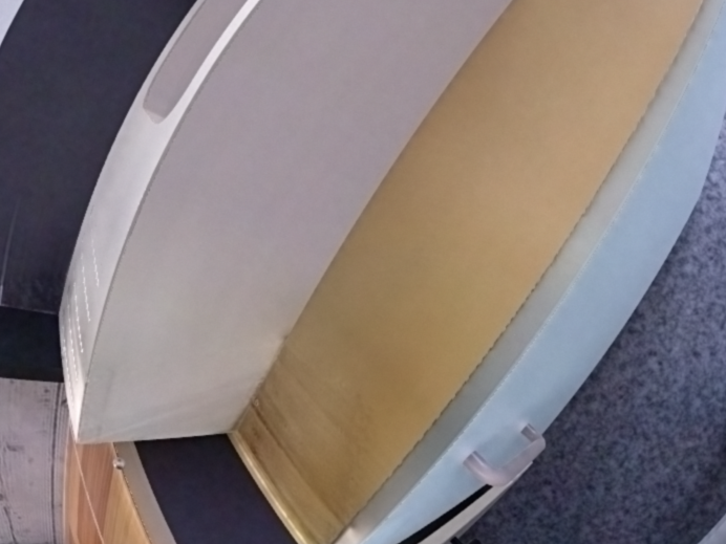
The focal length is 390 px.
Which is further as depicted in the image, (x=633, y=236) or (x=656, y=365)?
(x=656, y=365)

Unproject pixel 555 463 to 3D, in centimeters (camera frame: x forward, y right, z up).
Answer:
(47.0, 27.9, -27.9)

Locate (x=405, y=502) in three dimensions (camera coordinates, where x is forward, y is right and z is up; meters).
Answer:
(0.145, 0.017, -0.098)

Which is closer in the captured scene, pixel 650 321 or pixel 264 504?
pixel 264 504

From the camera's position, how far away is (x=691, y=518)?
31.7 centimetres

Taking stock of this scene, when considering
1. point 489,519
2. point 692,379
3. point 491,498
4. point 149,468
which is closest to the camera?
point 149,468

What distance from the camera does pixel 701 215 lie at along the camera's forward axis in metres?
0.41

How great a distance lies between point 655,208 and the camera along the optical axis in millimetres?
166

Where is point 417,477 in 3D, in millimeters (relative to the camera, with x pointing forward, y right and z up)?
(140, 21, -83)

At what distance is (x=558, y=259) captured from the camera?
12.8 centimetres

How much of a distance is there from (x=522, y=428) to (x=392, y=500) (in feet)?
0.52

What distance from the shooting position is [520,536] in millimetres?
465

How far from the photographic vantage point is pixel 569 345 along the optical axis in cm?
18.6

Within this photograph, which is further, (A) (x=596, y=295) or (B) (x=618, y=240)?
(A) (x=596, y=295)

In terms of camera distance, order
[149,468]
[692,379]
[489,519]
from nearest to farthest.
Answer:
[149,468], [692,379], [489,519]

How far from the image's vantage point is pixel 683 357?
1.292 feet

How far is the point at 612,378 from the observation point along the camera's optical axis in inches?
17.81

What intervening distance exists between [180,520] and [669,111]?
27.9 centimetres

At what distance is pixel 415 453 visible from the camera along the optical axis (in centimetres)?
14.3

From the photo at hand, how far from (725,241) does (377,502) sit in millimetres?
583

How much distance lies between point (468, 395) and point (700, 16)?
0.21 m

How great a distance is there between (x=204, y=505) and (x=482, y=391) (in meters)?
0.15

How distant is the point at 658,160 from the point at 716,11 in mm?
93
